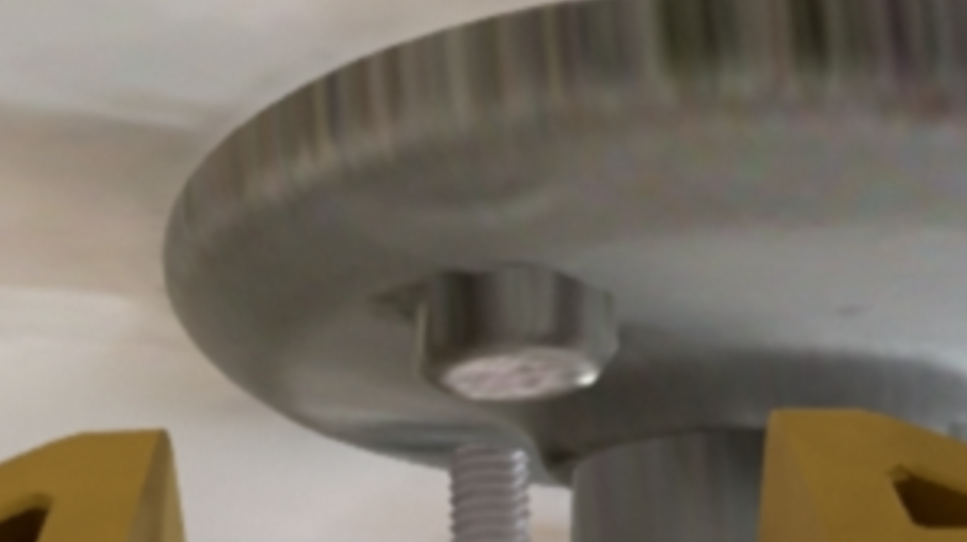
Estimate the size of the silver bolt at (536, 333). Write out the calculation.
Physical span: about 1.1 cm
Opposite edges: (413, 333), (614, 333)
Apparent span = 614 - 413 = 201 px
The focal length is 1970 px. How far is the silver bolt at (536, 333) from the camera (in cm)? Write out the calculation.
Depth = focal length * physical span / apparent span = 1970 * 1.1 / 201 = 10.8 cm
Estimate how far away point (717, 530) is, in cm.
11.3
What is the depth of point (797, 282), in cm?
10.6
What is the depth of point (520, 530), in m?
0.14
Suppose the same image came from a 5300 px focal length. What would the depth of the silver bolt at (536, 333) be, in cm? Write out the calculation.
Depth = focal length * physical span / apparent span = 5300 * 1.1 / 201 = 29.0 cm
